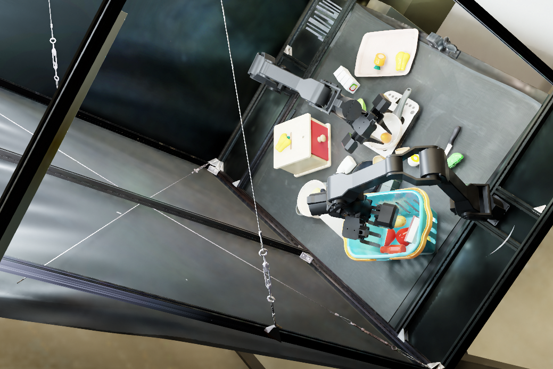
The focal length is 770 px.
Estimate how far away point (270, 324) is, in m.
1.685
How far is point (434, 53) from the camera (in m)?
2.273
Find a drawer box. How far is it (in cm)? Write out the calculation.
Position in the image: (308, 157)
Opposite edges: (302, 115), (302, 175)
Size in pixels = 175 − 115 = 60 px
Actual size ≈ 20.2 cm
Distance from the camera = focal length × actual size / size in pixels = 770 × 20.2 / 60 = 259.2 cm
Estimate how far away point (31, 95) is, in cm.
227.7
